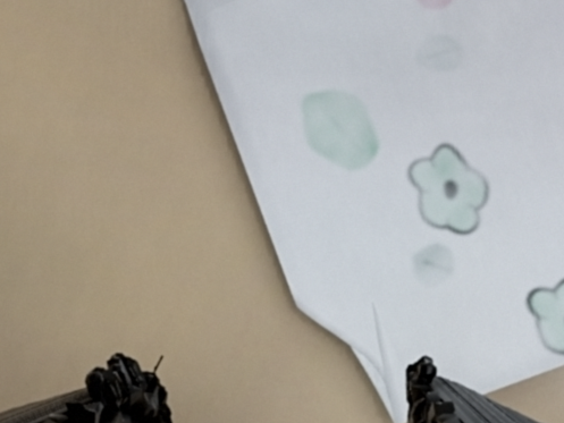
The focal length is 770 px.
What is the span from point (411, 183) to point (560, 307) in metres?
0.04

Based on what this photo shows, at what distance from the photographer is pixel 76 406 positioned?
0.07 m

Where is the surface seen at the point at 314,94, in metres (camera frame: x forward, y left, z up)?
(0.164, -0.007, 0.024)

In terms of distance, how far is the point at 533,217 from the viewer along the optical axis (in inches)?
6.06

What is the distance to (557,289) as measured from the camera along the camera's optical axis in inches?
5.99

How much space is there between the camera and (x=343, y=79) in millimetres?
163

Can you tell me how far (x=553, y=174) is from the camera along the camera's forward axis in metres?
0.15

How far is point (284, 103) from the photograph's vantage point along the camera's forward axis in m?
0.17

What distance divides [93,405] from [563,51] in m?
0.12

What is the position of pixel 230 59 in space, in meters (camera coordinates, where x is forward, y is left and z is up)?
(0.167, 0.010, 0.032)

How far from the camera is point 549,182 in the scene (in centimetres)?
15.4

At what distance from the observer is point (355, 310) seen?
159mm

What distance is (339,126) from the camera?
16.2 cm

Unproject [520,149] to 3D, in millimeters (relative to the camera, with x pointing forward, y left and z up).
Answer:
(155, -49, 13)

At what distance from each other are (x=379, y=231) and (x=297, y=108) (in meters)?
0.03
